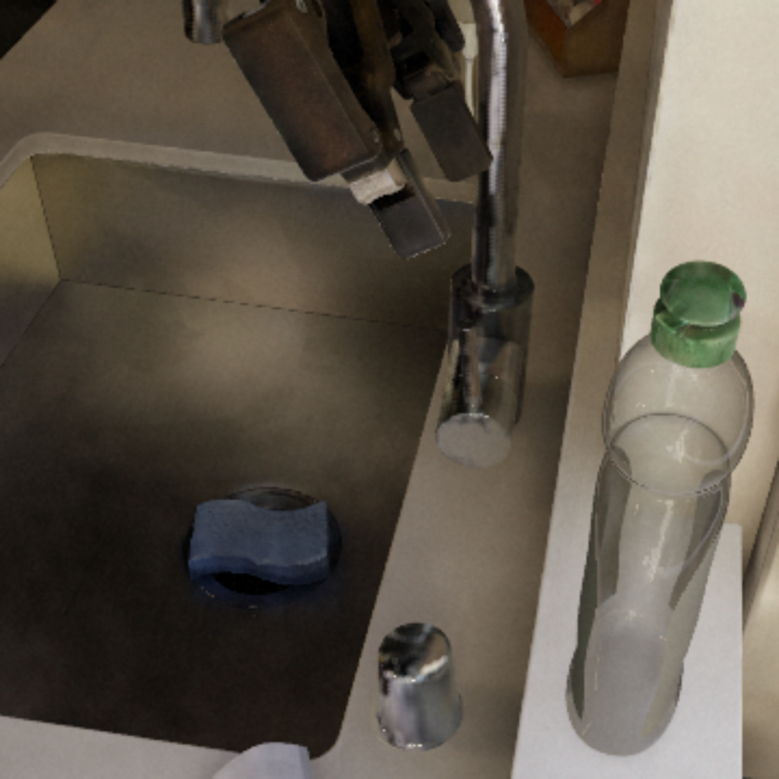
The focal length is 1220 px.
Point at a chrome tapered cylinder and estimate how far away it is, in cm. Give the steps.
Location: (412, 667)
Edge pixels: (378, 687), (456, 687)
Size in the image = 456 - 378 = 78 px
Real size: about 4.0 cm
Depth = focal length * real size / size in the image = 1220 * 4.0 / 78 = 62.6 cm
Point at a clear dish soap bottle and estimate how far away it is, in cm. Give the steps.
Location: (663, 477)
Edge pixels: (588, 536), (711, 560)
Size in the image = sqrt((711 - 588)^2 + (560 - 536)^2) = 125 px
Real size: about 4.6 cm
Depth = focal length * real size / size in the image = 1220 * 4.6 / 125 = 44.9 cm
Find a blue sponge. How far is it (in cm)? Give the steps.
Location: (286, 557)
Edge pixels: (190, 542), (328, 542)
Size in the image = 328 - 190 = 138 px
Real size: about 10.7 cm
Depth = focal length * real size / size in the image = 1220 * 10.7 / 138 = 94.6 cm
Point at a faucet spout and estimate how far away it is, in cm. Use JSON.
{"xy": [505, 16], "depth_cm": 63.3}
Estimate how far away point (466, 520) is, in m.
0.764
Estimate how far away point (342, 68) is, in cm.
43.9
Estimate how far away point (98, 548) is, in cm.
95.2
